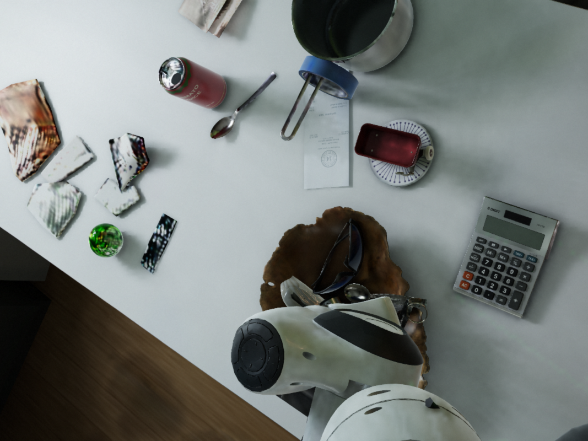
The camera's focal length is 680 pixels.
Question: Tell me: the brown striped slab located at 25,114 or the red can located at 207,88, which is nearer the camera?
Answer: The red can

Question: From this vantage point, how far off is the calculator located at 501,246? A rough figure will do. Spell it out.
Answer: Thirty-eight inches

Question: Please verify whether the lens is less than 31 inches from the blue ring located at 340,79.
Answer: No

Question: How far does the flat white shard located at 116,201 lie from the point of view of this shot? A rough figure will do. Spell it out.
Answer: Fifty-two inches

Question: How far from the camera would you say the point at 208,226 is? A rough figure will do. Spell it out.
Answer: Forty-eight inches

